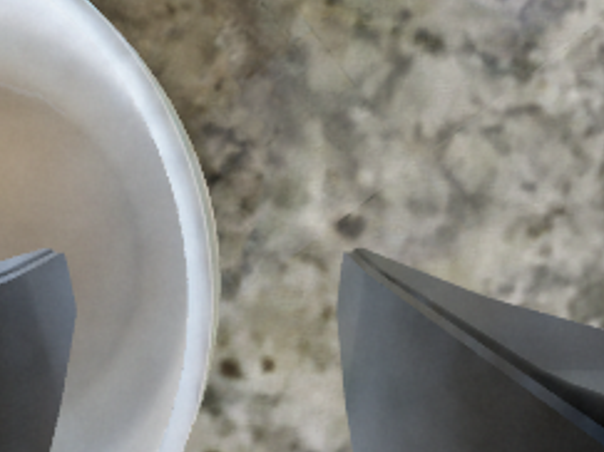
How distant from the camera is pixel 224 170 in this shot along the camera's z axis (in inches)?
8.36

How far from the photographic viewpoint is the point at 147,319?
199 mm

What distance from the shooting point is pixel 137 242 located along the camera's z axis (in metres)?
0.202

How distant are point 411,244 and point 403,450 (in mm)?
146

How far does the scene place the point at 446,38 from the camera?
0.705ft

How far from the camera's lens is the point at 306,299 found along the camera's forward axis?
0.215 m

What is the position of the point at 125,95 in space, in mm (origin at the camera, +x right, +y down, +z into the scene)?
(-38, -28, 183)

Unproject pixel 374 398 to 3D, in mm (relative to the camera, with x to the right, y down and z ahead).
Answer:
(7, 16, 84)

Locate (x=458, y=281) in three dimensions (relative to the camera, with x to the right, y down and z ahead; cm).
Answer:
(3.8, 1.3, 21.7)

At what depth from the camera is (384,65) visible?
0.703 feet

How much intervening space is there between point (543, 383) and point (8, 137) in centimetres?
17.8

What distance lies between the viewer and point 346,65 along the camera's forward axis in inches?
8.41

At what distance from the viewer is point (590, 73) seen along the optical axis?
0.218 m

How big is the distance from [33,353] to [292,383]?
0.132 meters

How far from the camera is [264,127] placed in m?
0.213
